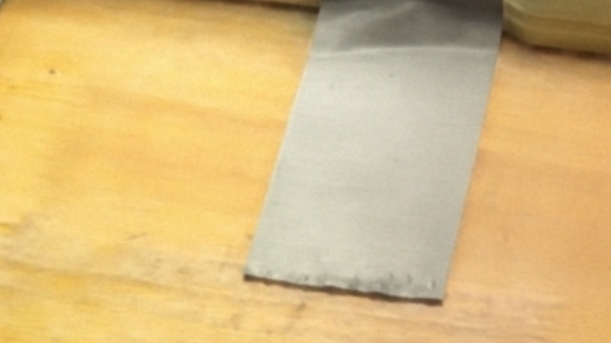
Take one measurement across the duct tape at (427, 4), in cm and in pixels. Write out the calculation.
Physical span ≈ 4.8 cm
Opposite edges: (316, 20), (496, 61)
Span in pixels = √((496 - 316)² + (61 - 20)²) = 185 px
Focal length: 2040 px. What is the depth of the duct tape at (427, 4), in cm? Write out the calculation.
Distance from the camera = focal length × physical span / span in pixels = 2040 × 4.8 / 185 = 52.9 cm
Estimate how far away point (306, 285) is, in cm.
47.4
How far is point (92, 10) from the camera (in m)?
0.55
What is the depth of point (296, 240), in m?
0.48
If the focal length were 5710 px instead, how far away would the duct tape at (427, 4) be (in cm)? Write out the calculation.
Distance from the camera = focal length × physical span / span in pixels = 5710 × 4.8 / 185 = 148.2 cm
